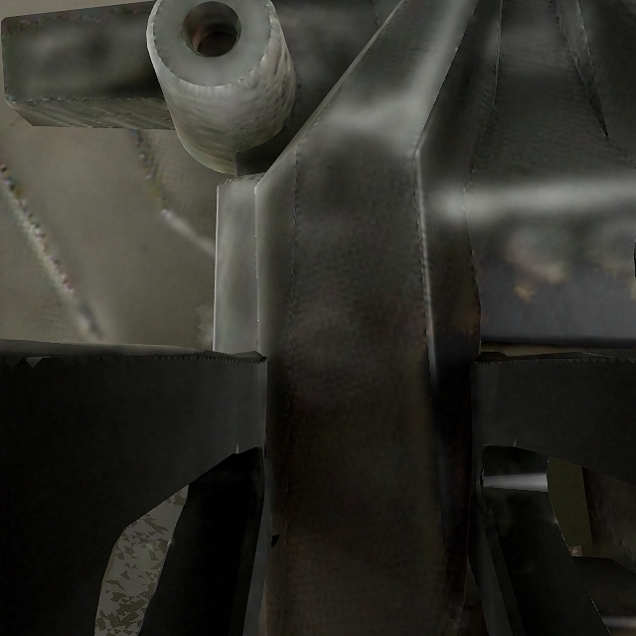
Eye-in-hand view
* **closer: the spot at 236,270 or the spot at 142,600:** The spot at 236,270.
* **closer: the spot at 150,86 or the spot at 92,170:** The spot at 150,86.
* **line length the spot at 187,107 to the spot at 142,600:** 13.7 cm.
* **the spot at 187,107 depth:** 8.9 cm.
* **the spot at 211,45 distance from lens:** 9.0 cm.
